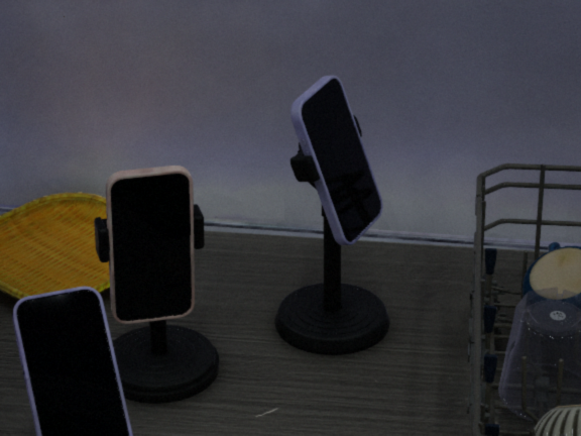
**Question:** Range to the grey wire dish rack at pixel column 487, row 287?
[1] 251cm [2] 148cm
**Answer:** [2]

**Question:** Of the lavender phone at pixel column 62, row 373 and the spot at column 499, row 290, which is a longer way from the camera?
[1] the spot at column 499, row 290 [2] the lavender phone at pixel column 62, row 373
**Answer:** [1]

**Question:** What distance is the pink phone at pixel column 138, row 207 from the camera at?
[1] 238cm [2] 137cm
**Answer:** [2]

